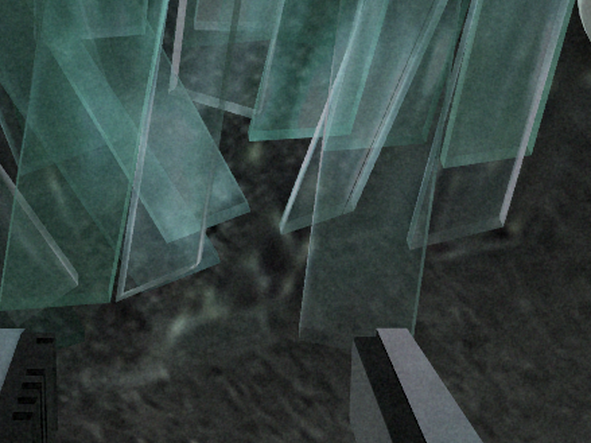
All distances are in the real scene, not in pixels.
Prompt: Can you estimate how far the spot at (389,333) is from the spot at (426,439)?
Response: 3.0 cm

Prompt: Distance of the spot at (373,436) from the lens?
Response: 13.7 cm

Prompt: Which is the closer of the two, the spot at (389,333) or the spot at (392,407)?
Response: the spot at (392,407)

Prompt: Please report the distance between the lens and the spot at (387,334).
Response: 15.4 cm

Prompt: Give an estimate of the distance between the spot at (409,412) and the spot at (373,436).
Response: 0.7 cm

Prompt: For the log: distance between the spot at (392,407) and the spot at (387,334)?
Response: 2.1 cm

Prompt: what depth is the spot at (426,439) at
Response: 12.5 cm

